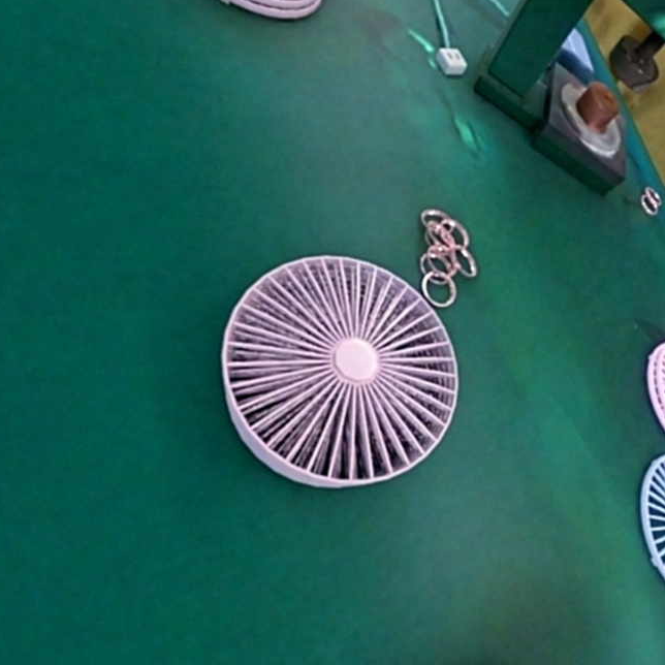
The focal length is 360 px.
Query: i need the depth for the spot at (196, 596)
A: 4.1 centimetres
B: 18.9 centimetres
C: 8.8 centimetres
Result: B
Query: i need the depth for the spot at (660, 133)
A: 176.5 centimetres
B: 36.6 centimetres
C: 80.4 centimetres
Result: A
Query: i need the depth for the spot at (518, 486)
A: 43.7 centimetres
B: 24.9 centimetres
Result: B
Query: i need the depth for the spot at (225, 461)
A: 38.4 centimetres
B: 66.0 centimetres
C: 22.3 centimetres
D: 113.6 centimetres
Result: C
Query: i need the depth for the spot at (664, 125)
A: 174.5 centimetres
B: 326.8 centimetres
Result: A
